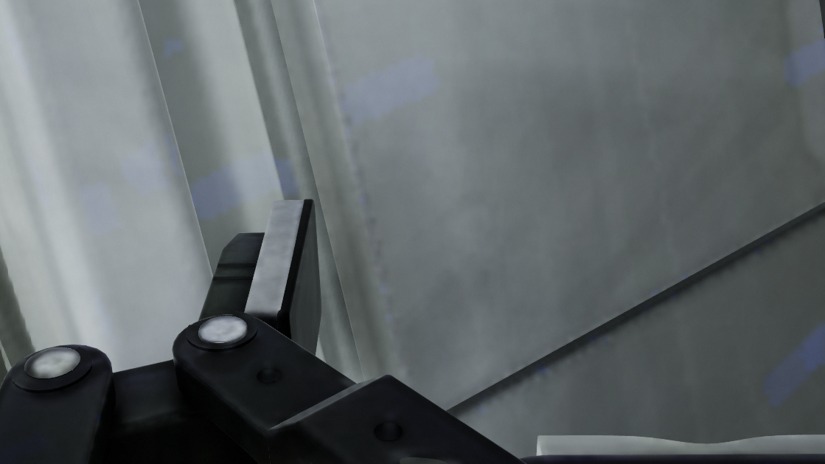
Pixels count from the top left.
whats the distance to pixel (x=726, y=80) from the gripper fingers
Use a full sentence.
From the end effector fingertips to pixel (x=726, y=80) it is 12.5cm.
